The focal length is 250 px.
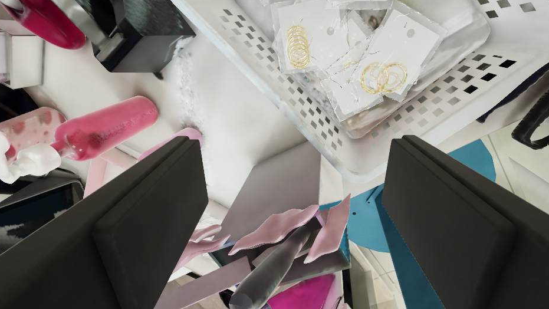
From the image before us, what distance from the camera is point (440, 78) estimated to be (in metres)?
0.233

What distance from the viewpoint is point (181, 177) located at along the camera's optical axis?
0.063 m

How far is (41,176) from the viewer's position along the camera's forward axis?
0.406m

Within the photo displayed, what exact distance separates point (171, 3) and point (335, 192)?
257 mm

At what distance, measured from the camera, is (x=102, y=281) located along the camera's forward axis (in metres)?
0.041

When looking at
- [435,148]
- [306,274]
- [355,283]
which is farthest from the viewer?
[355,283]

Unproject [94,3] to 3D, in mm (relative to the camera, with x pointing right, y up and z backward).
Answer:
(-168, 140, -244)

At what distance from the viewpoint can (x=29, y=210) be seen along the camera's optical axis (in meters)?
0.364

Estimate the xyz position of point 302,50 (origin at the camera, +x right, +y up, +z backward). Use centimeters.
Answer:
(2.7, 9.8, -23.7)

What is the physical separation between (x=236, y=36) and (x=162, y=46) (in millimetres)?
80

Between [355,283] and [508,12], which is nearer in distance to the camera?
[508,12]

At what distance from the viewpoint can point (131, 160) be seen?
362 millimetres

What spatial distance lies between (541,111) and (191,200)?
30.9 centimetres

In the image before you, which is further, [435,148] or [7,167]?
[7,167]

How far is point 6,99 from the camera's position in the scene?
1.152 ft

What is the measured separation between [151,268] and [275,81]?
0.668 feet

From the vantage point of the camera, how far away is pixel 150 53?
0.812 feet
